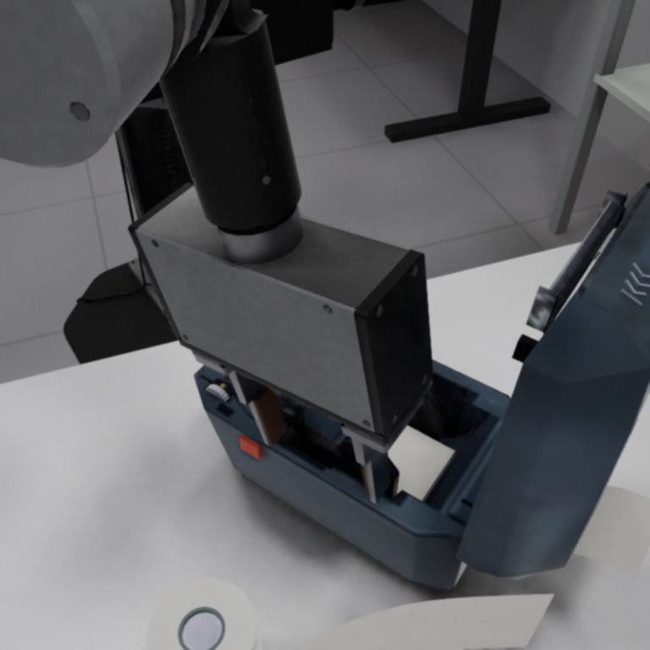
Q: the depth at the surface at 79,37?
A) 5.2 inches
B) 2.8 inches
C) 1.5 inches
A: A)
Q: the depth at the surface at 514,649?
A) 26.9 inches
B) 60.9 inches
C) 17.9 inches
D) 40.5 inches
A: C)
Q: Estimate the camera's range to the surface at 491,537.
A) 14.5 inches
B) 7.0 inches
A: A)
Q: Guess how far the surface at 563,353 is from the lens.
A) 10.6 inches
B) 7.1 inches
C) 15.8 inches
D) 4.8 inches
A: A)
Q: depth from camera for the surface at 436,282
A) 116.2 inches
B) 28.6 inches
C) 233.9 inches
D) 57.7 inches
A: B)
Q: What's the extra depth of the surface at 599,56 beyond the surface at 105,65?
A) 58.3 inches
B) 89.6 inches
A: A)
Q: Any idea how far the surface at 105,65 is from the surface at 491,537?
A) 23.9 inches
B) 6.6 inches
C) 12.6 inches
D) 3.5 inches
A: C)
